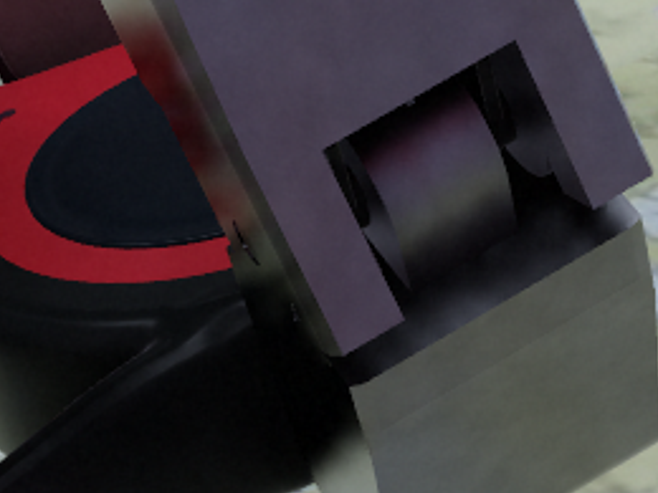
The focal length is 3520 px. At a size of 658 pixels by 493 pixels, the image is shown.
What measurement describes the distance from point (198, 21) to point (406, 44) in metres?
0.02

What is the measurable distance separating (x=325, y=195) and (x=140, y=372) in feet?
0.19

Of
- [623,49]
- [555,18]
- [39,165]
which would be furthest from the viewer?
[623,49]

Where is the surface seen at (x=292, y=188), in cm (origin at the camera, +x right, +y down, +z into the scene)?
(-0.3, -0.5, 31.7)

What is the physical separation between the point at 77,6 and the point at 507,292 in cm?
12.4

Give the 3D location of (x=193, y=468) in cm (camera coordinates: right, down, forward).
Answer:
(-1.4, 2.4, 37.4)

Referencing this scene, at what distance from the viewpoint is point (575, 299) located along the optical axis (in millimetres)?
340

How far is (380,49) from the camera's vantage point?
0.32m

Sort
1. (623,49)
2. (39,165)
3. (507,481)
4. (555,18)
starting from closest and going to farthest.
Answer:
(555,18) → (507,481) → (39,165) → (623,49)

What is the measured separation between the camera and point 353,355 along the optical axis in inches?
13.14

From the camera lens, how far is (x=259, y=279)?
1.104 feet

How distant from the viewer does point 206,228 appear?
38.9 centimetres

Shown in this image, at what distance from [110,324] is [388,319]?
64 mm

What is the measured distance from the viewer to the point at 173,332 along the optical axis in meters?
0.38

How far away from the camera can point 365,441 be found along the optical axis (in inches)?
13.34

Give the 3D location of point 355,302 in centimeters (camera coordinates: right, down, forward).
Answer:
(0.2, 0.5, 32.2)

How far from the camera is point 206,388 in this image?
373mm

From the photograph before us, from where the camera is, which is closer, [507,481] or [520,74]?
[520,74]

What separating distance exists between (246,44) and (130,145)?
9.9 cm

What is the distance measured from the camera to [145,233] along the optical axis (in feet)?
1.28

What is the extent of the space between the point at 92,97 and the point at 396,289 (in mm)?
97

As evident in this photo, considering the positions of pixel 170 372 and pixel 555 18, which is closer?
pixel 555 18
